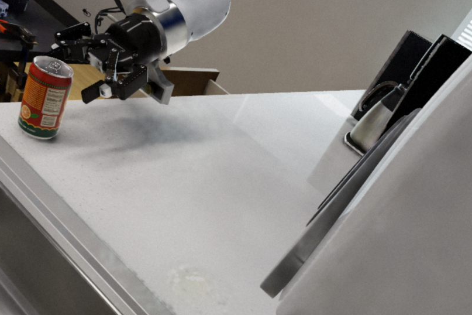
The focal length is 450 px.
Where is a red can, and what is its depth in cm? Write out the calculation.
Pixel: (56, 82)
Opposite edges: (35, 138), (55, 58)
Span in pixels = √((55 - 35)² + (138 - 58)²) = 82 px
Actual span ≈ 11.6 cm
Distance from the camera = focal length × actual span / span in pixels = 450 × 11.6 / 82 = 63.7 cm
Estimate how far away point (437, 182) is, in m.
0.196
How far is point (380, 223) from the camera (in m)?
0.214
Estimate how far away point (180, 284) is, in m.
0.565
